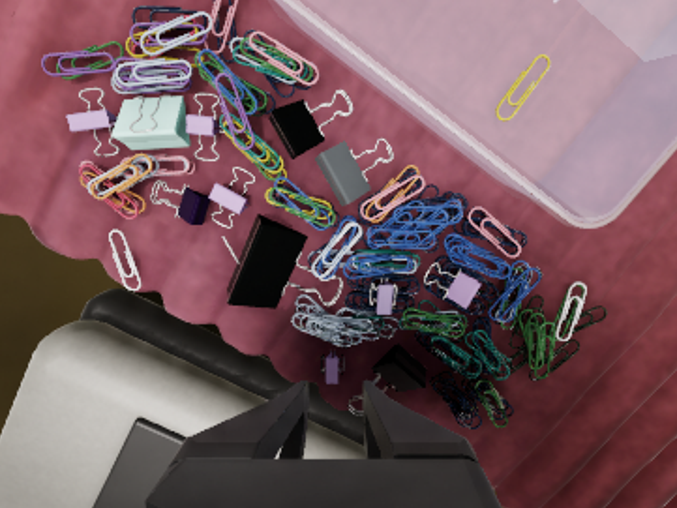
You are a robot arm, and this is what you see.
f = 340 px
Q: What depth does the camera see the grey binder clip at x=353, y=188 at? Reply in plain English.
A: From the look of it, the grey binder clip at x=353, y=188 is 147 mm from the camera.
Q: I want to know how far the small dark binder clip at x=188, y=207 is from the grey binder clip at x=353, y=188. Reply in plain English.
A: The small dark binder clip at x=188, y=207 and the grey binder clip at x=353, y=188 are 72 mm apart.
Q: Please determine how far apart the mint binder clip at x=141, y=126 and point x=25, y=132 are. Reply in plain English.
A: The straight-line distance between the mint binder clip at x=141, y=126 and point x=25, y=132 is 59 mm.
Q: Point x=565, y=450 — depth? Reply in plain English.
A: The distance between the lens and point x=565, y=450 is 183 mm.
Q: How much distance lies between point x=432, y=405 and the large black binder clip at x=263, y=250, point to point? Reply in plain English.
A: Straight-line distance, point x=432, y=405 to the large black binder clip at x=263, y=250: 119 mm.
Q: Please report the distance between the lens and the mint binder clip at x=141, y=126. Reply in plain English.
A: The distance from the camera to the mint binder clip at x=141, y=126 is 139 mm.
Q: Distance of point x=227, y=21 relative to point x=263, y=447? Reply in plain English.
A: Straight-line distance, point x=263, y=447 to point x=227, y=21: 150 mm.
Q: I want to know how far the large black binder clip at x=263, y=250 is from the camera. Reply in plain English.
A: The large black binder clip at x=263, y=250 has a depth from the camera of 147 mm.
